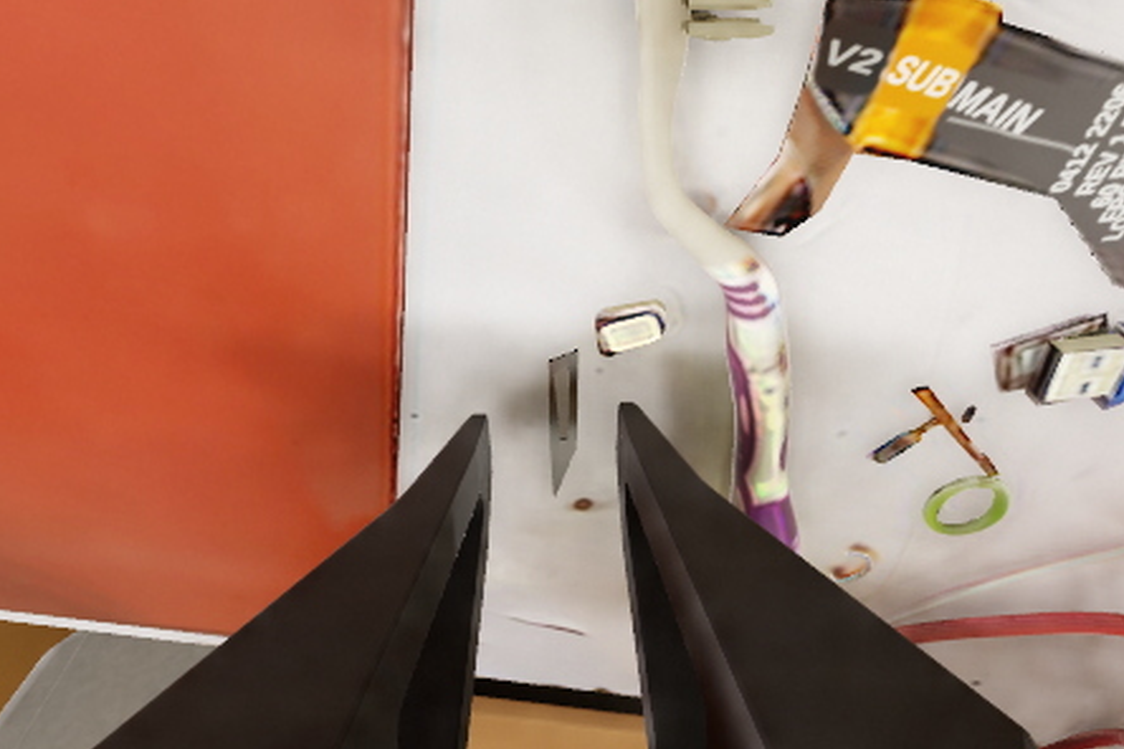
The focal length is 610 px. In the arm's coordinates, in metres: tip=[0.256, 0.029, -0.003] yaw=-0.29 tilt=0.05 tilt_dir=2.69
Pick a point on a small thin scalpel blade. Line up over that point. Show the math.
Small thin scalpel blade: at (560, 454)
Where the gripper would land: (554, 406)
Error right in the image ~ 0.002 m
Error up in the image ~ -0.013 m
Image right, in the arm's axes = (cos(yaw), sin(yaw)) = (cos(-0.29), sin(-0.29)) = (0.958, -0.286)
Image up, in the arm's axes = (-sin(yaw), cos(yaw)) = (0.286, 0.958)
Move = error right * image right + error up * image up = 0.002 * (0.958, -0.286) + (-0.013) * (0.286, 0.958) = (-0.002, -0.013) m
New position = tip + move = (0.256, 0.029) + (-0.002, -0.013) = (0.254, 0.016) m
Length of the move = sqrt((-0.002)**2 + (-0.013)**2) = 0.013 m
Already lined up (within 0.02 m)? 0.013 < 0.02, so yes
